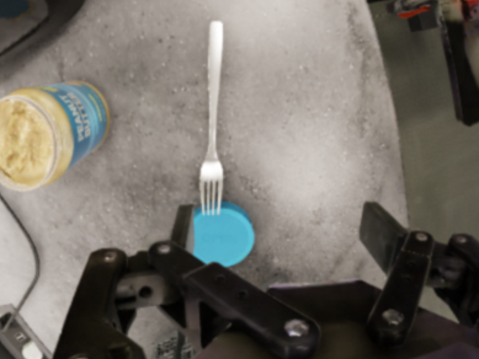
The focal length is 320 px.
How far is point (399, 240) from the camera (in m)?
0.119
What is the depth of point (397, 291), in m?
0.077
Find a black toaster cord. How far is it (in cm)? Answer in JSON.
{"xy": [5, 319], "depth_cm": 37.6}
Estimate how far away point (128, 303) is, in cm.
10.2
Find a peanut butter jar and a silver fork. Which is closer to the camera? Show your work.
Peanut butter jar: at (64, 122), depth ≈ 20.2 cm
Silver fork: at (207, 167), depth ≈ 32.1 cm
Compare the depths: 20.2 < 32.1
Closer: peanut butter jar
